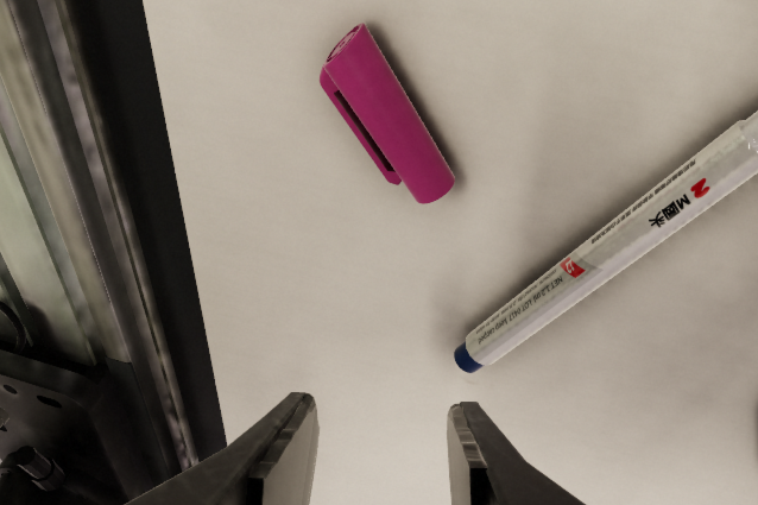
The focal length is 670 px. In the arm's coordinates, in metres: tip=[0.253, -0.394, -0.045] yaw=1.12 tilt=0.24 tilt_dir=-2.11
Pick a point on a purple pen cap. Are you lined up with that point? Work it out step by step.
Purple pen cap: at (367, 105)
Spot straight below the gripper: (433, 234)
Gap right in the image ≈ -0.012 m
Gap up in the image ≈ 0.044 m
Image right, in the arm's axes = (cos(yaw), sin(yaw)) = (cos(1.12), sin(1.12)) = (0.436, 0.900)
Image up, in the arm's axes = (-sin(yaw), cos(yaw)) = (-0.900, 0.436)
Move = gap right × image right + gap up × image up = -0.012 × (0.436, 0.900) + 0.044 × (-0.900, 0.436) = (-0.045, 0.008) m
Target = tip + move = (0.253, -0.394) + (-0.045, 0.008) = (0.208, -0.386) m
Length of the move = √((-0.045)² + 0.008²) = 0.046 m
Lined up (within 0.02 m)? 0.046 ≥ 0.02, so no
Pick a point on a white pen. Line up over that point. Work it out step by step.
White pen: at (662, 221)
Spot straight below the gripper: (433, 234)
Gap right in the image ≈ 0.052 m
Gap up in the image ≈ 0.023 m
Image right, in the arm's axes = (cos(yaw), sin(yaw)) = (cos(1.12), sin(1.12)) = (0.436, 0.900)
Image up, in the arm's axes = (-sin(yaw), cos(yaw)) = (-0.900, 0.436)
Move = gap right × image right + gap up × image up = 0.052 × (0.436, 0.900) + 0.023 × (-0.900, 0.436) = (0.002, 0.057) m
Target = tip + move = (0.253, -0.394) + (0.002, 0.057) = (0.255, -0.337) m
Length of the move = √(0.002² + 0.057²) = 0.057 m
Already lined up (within 0.02 m)? 0.057 ≥ 0.02, so no
